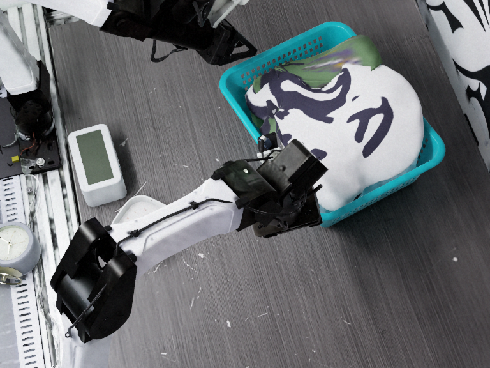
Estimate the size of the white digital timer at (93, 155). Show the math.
Physical span ≈ 14.3 cm
Endpoints: (86, 127), (107, 203)
Span in pixels = √((107 − 86)² + (203 − 127)²) = 79 px
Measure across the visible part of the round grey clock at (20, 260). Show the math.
Physical span ≈ 10.5 cm
Endpoints: (20, 222), (20, 284)
Span in pixels = 284 − 222 = 62 px
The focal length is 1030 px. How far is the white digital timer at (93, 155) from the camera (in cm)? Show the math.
Distance = focal length × physical span / span in pixels = 1030 × 14.3 / 79 = 186.4 cm
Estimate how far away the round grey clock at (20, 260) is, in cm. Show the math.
Distance = focal length × physical span / span in pixels = 1030 × 10.5 / 62 = 174.4 cm
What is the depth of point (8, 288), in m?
1.747
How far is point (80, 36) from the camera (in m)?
2.037
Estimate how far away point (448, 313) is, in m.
1.660
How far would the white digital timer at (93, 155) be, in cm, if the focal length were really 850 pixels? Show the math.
Distance = focal length × physical span / span in pixels = 850 × 14.3 / 79 = 153.9 cm
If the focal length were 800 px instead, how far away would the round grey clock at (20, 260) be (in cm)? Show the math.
Distance = focal length × physical span / span in pixels = 800 × 10.5 / 62 = 135.5 cm
